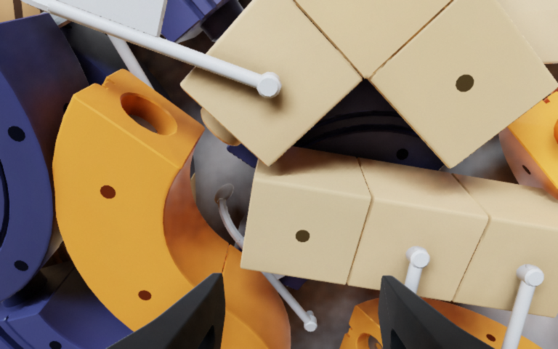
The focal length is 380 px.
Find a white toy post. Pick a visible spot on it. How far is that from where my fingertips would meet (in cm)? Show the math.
Where the fingertips would meet: pixel (301, 291), depth ≈ 11.3 cm
White toy post: pixel (145, 30), depth ≈ 9.2 cm
Ahead = object depth - fingertip depth = 9.2 - 11.3 = -2.1 cm
Right of the fingertips ≈ -3.8 cm
Down from the fingertips ≈ -6.9 cm
Straight-line distance = √(ahead² + right² + down²) = √((-2.1)² + (-3.8)² + (-6.9)²) = 8.2 cm
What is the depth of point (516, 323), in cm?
11.9
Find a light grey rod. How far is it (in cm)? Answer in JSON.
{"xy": [309, 318], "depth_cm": 17.3}
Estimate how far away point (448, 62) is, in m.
0.096
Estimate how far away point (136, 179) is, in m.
0.109
